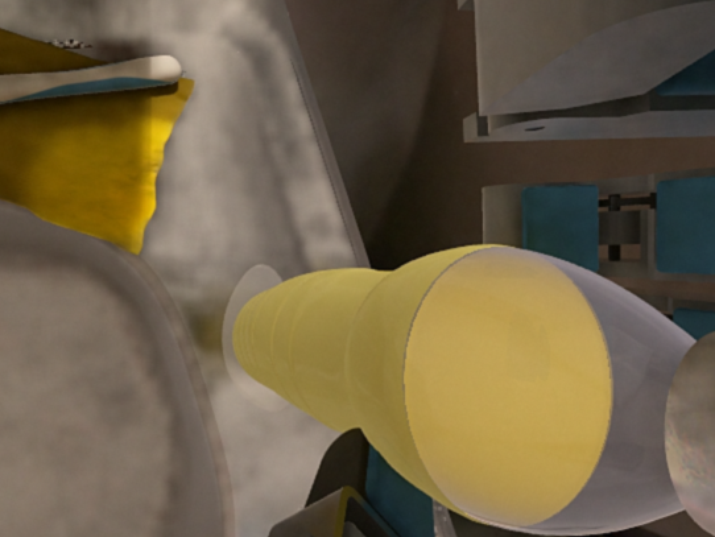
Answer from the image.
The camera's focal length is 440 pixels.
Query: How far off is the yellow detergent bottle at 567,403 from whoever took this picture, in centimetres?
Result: 6.6 cm
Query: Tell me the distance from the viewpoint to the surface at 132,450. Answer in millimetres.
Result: 365 mm
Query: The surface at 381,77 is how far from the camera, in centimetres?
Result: 38.3 cm
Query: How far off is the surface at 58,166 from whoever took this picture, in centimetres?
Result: 24.3 cm
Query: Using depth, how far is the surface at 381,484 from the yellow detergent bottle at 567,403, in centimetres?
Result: 4.6 cm
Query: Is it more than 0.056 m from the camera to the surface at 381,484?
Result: yes
